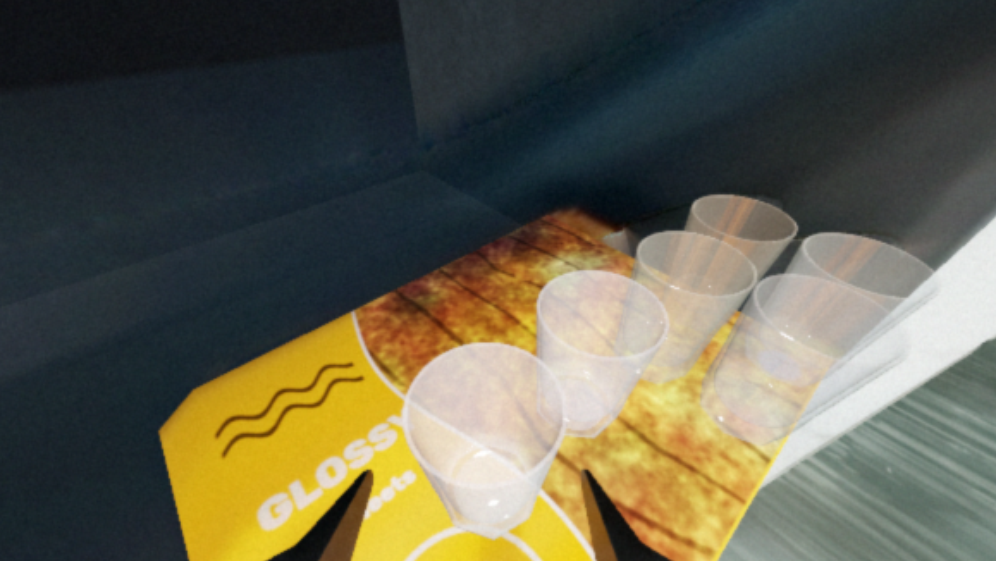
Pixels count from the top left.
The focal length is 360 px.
lateral delta fingertips to the small clear glass seen at (x=584, y=341)
Give it in inches.
Right by 2.0 inches.

Lateral shift needed to align the end effector with the clear glass seen at (x=465, y=419) in inches?
Left by 0.3 inches.

Before approaching the point at (x=296, y=511), how far must I move horizontally and vertically to be lined up in inches?
Left by 3.1 inches, then down by 1.9 inches.

